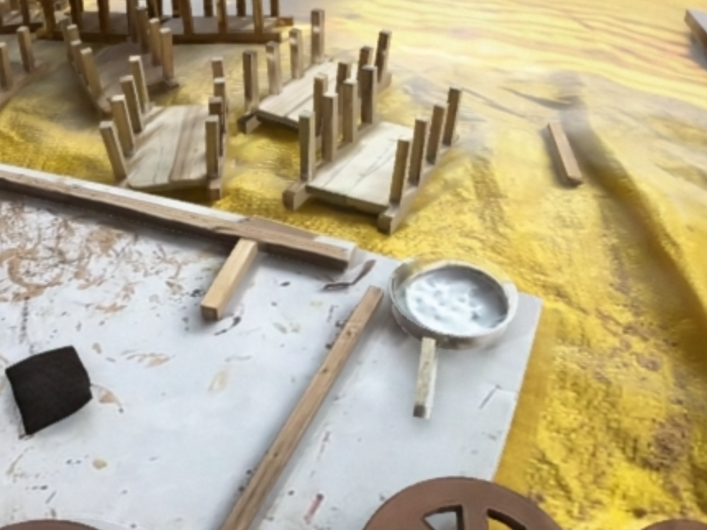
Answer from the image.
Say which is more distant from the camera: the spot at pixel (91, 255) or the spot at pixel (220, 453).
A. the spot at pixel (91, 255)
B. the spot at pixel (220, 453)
A.
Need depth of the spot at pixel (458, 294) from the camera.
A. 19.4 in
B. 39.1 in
A.
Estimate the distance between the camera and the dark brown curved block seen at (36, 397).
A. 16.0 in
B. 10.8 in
A.
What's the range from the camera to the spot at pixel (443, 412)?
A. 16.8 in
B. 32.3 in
A.
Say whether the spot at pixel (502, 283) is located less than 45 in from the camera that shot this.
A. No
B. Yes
B.
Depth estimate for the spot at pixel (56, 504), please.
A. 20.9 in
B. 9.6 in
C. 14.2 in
C.
